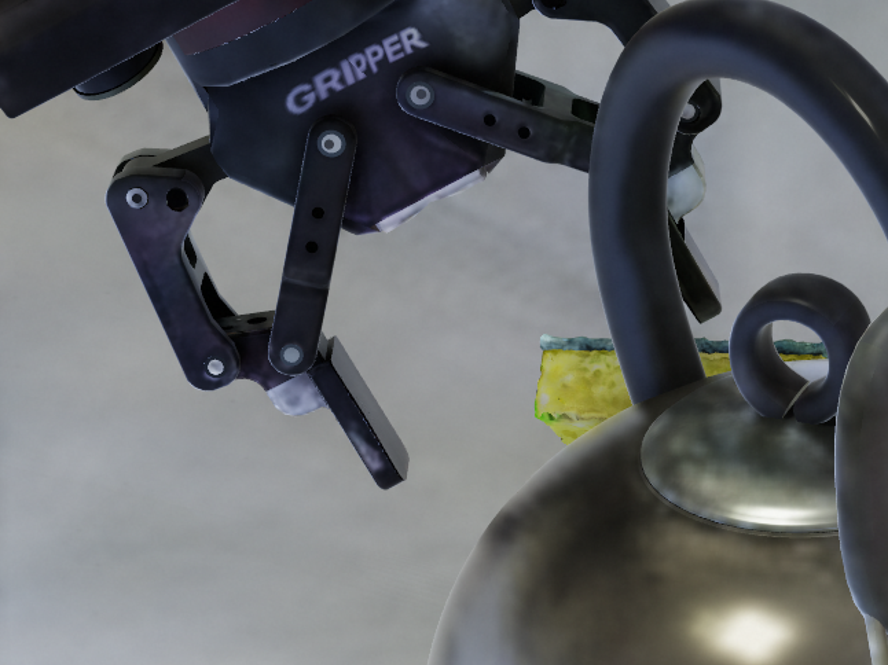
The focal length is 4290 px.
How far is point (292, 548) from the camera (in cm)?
116.8
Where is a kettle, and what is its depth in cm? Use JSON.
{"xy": [740, 474], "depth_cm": 92.3}
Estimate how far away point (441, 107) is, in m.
1.050
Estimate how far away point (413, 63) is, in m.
1.052
